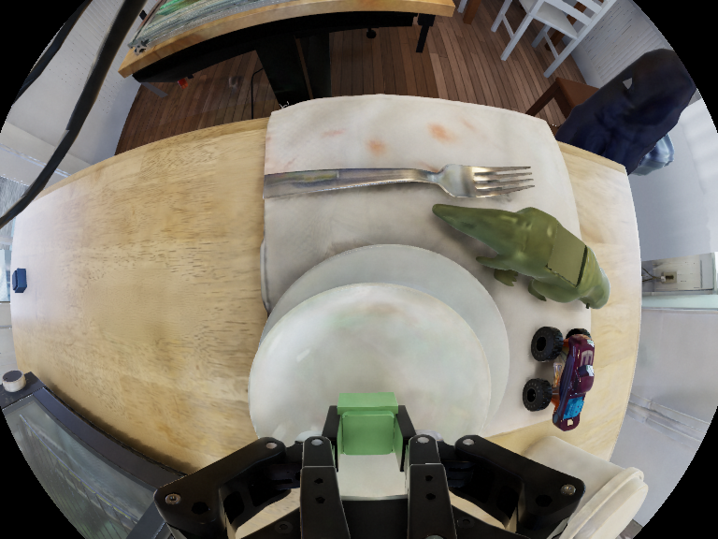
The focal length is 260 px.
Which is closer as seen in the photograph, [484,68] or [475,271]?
[475,271]

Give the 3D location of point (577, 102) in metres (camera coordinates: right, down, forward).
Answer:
(0.921, -0.704, 0.683)

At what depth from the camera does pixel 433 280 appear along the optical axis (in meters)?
0.164

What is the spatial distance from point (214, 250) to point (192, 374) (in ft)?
0.341

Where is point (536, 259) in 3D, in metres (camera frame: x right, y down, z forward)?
(0.102, -0.006, 0.129)

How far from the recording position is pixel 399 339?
16.8 centimetres

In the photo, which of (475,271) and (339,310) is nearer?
(339,310)

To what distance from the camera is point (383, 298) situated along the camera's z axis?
141 millimetres

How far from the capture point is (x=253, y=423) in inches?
4.83

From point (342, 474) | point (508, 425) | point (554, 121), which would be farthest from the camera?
point (554, 121)

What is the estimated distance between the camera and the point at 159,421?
0.170 m

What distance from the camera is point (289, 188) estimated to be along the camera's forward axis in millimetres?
178

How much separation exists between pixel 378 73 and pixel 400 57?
8.19 inches

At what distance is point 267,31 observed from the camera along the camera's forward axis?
307 mm

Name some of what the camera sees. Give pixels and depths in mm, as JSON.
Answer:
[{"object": "green block", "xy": [379, 412], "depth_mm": 121}, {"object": "toy monster truck", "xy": [578, 360], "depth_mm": 133}, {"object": "green reptile toy", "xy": [528, 235], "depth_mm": 132}, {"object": "silver fork", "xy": [304, 181], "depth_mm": 177}]

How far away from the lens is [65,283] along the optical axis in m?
0.176

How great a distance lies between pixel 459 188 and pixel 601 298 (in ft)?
0.451

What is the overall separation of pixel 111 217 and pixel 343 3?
428 mm
